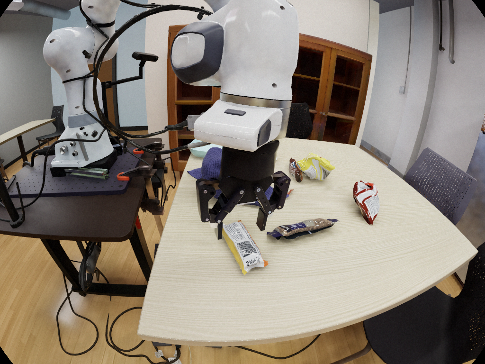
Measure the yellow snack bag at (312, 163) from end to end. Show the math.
Real span ≈ 9.2 cm
Edges: (305, 156), (326, 177)
Apparent span = √((326 − 305)² + (177 − 156)²) = 30 px
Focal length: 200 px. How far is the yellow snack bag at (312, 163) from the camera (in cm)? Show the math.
Depth = focal length × real span ÷ apparent span = 200 × 9.2 ÷ 30 = 61.3 cm
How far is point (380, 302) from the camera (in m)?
0.243
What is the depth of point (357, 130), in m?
1.713
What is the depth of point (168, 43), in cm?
126.9
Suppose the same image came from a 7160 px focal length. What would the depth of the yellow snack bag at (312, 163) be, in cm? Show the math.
Depth = focal length × real span ÷ apparent span = 7160 × 9.2 ÷ 30 = 2195.7 cm
